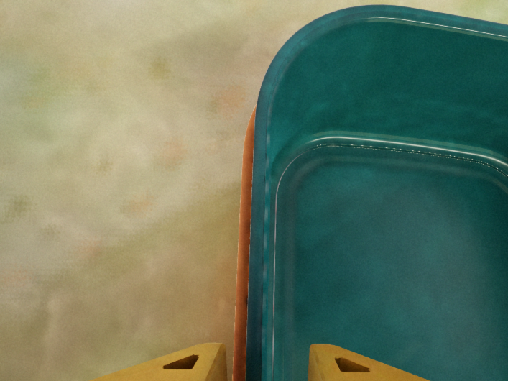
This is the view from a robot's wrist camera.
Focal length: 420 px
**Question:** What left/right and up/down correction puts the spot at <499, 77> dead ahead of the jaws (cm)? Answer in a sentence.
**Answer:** You point straight at the spot at <499, 77> after moving 8.6 cm right and 4.7 cm up.

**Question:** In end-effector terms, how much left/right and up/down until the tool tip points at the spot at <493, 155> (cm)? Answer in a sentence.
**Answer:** Lining the jaws up with the spot at <493, 155> requires a translation of 10.5 cm right and 0.7 cm up.

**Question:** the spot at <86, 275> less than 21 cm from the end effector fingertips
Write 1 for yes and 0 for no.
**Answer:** 1

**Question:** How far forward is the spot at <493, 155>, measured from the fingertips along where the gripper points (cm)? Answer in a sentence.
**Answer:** Ignoring sideways offset, the spot at <493, 155> is ahead of the fingertips along the gripper's pointing direction by 12.8 cm.

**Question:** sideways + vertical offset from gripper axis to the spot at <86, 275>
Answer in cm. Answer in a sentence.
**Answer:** To center the spot at <86, 275> on the tool axis, the gripper moves 7.9 cm left and 3.0 cm down.

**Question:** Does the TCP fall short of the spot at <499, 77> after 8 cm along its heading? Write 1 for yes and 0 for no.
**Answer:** 1

